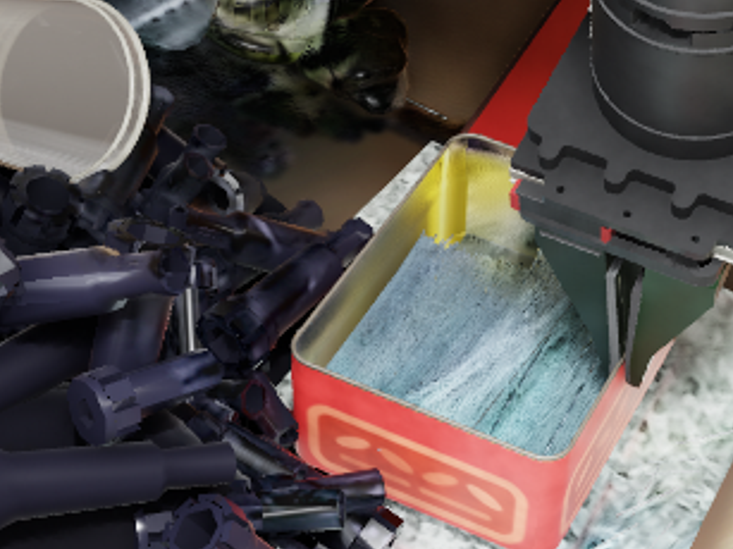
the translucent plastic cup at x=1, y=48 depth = 52.7 cm
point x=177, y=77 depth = 72.8 cm
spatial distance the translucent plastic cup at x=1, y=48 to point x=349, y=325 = 14.1 cm
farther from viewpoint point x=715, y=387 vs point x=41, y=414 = point x=715, y=387
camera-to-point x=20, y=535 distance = 45.7 cm
